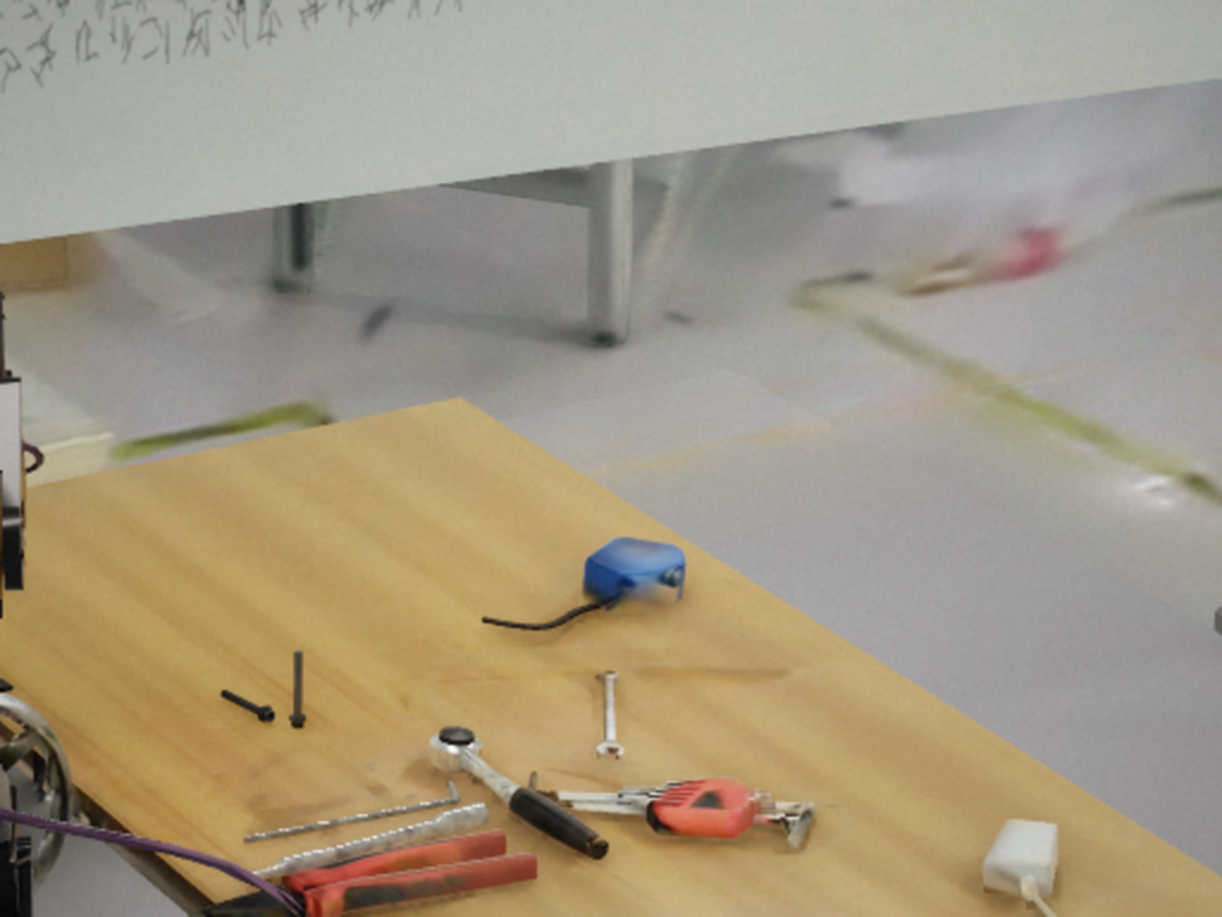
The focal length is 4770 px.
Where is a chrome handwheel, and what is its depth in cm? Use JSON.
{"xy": [10, 710], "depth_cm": 308.2}
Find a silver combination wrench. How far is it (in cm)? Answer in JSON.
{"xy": [609, 729], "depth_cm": 325.0}
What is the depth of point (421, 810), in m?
3.140
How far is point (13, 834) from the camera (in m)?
2.768
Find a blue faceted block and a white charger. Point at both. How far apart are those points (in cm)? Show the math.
Blue faceted block: at (633, 562), depth ≈ 344.8 cm
White charger: at (1010, 853), depth ≈ 304.2 cm
Gap across the image ≈ 29.7 cm
Depth gap = 344.8 - 304.2 = 40.6 cm
Straight-line distance = √(gap across the image² + depth gap²) = √(29.7² + 40.6²) = 50.3 cm
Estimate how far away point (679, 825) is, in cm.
310.6
